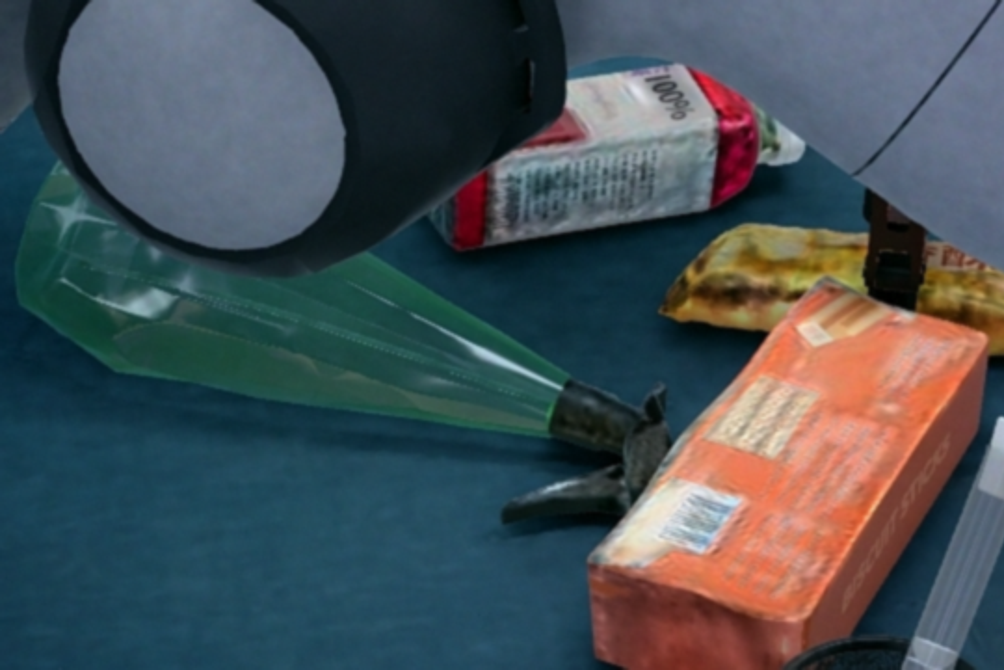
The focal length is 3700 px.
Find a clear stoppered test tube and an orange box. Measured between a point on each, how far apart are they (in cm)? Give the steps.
Clear stoppered test tube: pixel (934, 650), depth: about 135.9 cm
Orange box: pixel (779, 520), depth: about 149.2 cm
Gap across the image: about 6.5 cm
Depth gap = 149.2 - 135.9 = 13.3 cm
Distance = sqrt(gap across the image^2 + depth gap^2) = sqrt(6.5^2 + 13.3^2) = 14.8 cm
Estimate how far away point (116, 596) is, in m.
1.517
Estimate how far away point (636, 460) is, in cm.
157.1
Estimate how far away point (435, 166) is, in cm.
79.7
